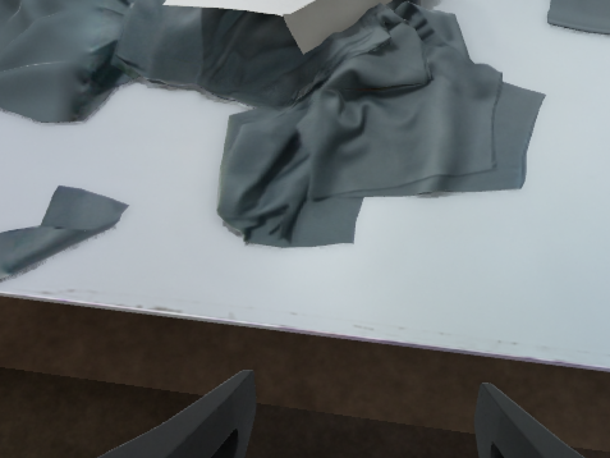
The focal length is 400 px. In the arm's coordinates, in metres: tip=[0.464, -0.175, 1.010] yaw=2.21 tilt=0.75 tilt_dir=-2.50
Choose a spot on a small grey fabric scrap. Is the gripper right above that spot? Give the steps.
Small grey fabric scrap: pixel (0, 250)
Where the gripper would land: (365, 394)
Offset right in the picture ≈ -0.288 m
Offset up in the picture ≈ 0.089 m
Picture right, in the arm's axes = (cos(yaw), sin(yaw)) = (cos(2.21), sin(2.21)) = (-0.597, 0.803)
Picture up, in the arm's axes = (-sin(yaw), cos(yaw)) = (-0.803, -0.597)
Move = offset right × picture right + offset up × picture up = -0.288 × (-0.597, 0.803) + 0.089 × (-0.803, -0.597) = (0.100, -0.284) m
New position = tip + move = (0.464, -0.175) + (0.100, -0.284) = (0.564, -0.459) m
Length of the move = √(0.100² + (-0.284)²) = 0.301 m
Lined up (within 0.02 m)? 0.301 ≥ 0.02, so no
